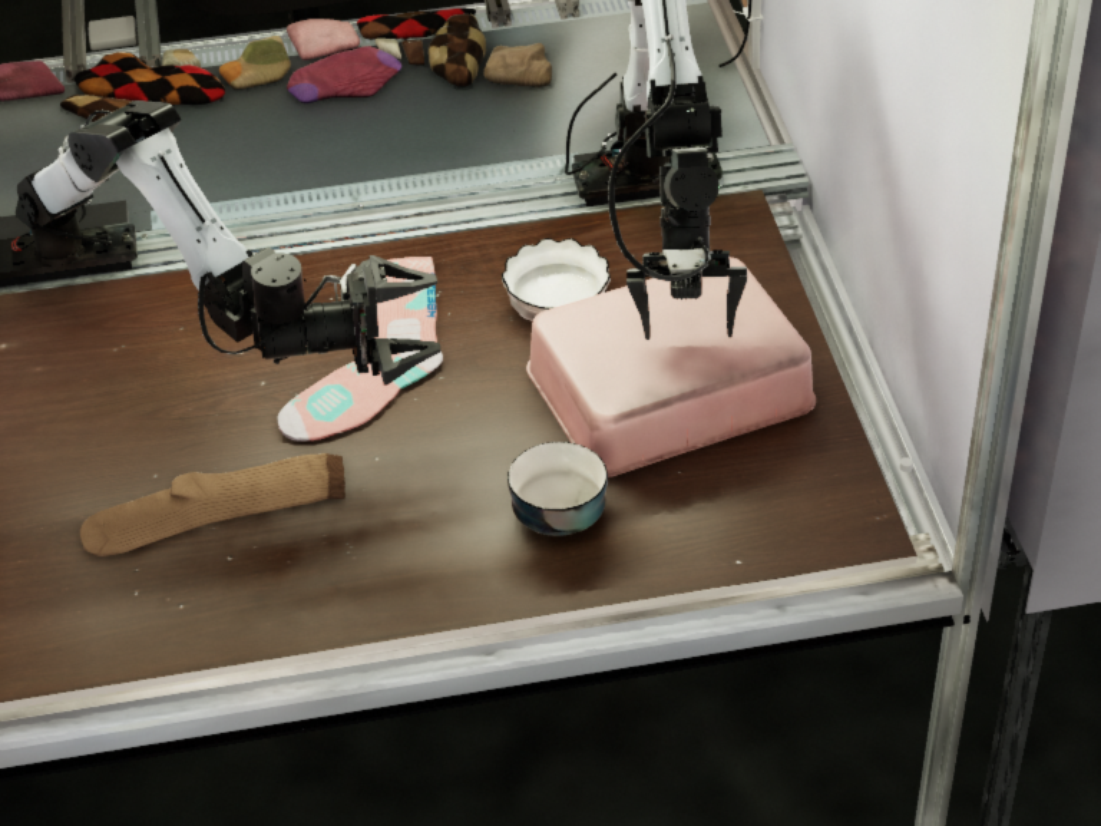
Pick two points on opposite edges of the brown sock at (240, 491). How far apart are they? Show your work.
Actual size ≈ 31.6 cm
Opposite edges: (80, 531), (343, 466)
Size in pixels = √((343 - 80)² + (531 - 466)²) = 271 px
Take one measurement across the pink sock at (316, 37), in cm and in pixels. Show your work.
Actual size ≈ 9.6 cm
Opposite edges: (292, 43), (354, 28)
Size in pixels = √((354 - 292)² + (43 - 28)²) = 64 px
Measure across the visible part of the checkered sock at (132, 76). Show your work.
Actual size ≈ 22.2 cm
Opposite edges: (81, 71), (225, 87)
Size in pixels = √((225 - 81)² + (87 - 71)²) = 145 px
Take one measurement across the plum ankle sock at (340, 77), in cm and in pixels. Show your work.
Actual size ≈ 17.0 cm
Opposite edges: (289, 91), (399, 62)
Size in pixels = √((399 - 289)² + (91 - 62)²) = 114 px
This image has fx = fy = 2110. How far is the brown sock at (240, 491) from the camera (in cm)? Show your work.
Depth = focal length · actual size / size in pixels = 2110 · 31.6 / 271 = 246.0 cm
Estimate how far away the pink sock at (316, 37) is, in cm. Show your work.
Depth = focal length · actual size / size in pixels = 2110 · 9.6 / 64 = 316.5 cm
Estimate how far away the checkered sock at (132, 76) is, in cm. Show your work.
Depth = focal length · actual size / size in pixels = 2110 · 22.2 / 145 = 323.0 cm
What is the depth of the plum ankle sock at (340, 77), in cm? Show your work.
Depth = focal length · actual size / size in pixels = 2110 · 17.0 / 114 = 314.6 cm
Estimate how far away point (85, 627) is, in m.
2.365
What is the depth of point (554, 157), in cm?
297.2
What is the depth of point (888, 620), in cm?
239.1
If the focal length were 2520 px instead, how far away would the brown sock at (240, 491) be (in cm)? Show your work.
Depth = focal length · actual size / size in pixels = 2520 · 31.6 / 271 = 293.8 cm
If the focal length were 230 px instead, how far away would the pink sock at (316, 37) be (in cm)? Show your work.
Depth = focal length · actual size / size in pixels = 230 · 9.6 / 64 = 34.5 cm
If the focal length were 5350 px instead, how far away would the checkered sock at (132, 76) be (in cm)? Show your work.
Depth = focal length · actual size / size in pixels = 5350 · 22.2 / 145 = 819.1 cm
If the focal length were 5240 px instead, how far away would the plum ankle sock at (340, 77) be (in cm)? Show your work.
Depth = focal length · actual size / size in pixels = 5240 · 17.0 / 114 = 781.4 cm
